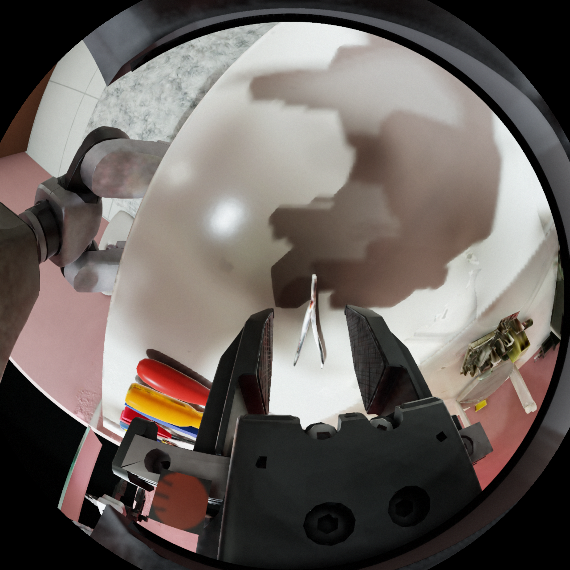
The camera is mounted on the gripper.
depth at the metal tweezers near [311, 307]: 0.110 metres.
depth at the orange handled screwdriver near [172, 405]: 0.168 metres.
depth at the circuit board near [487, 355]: 0.137 metres.
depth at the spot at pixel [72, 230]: 0.207 metres.
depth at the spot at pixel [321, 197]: 0.088 metres.
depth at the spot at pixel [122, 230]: 0.855 metres.
